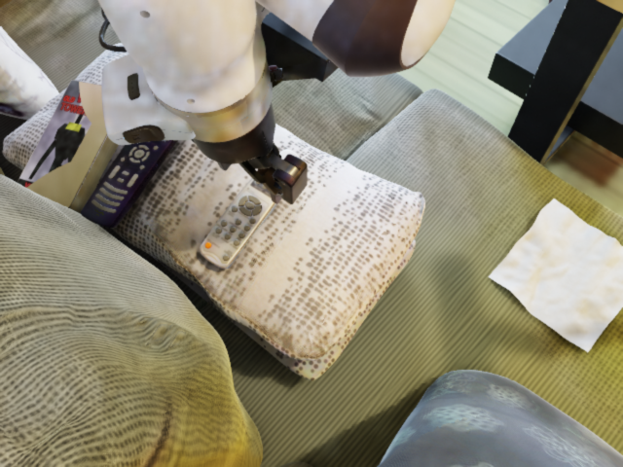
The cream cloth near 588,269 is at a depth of 74.3 centimetres.
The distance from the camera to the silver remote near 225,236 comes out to 62.5 centimetres.
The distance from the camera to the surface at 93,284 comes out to 48.7 centimetres.
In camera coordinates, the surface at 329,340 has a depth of 60.1 centimetres.
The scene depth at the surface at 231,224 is 63.1 centimetres.
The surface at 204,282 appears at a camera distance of 63.6 centimetres.
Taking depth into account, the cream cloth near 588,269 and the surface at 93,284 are 64.0 centimetres apart.
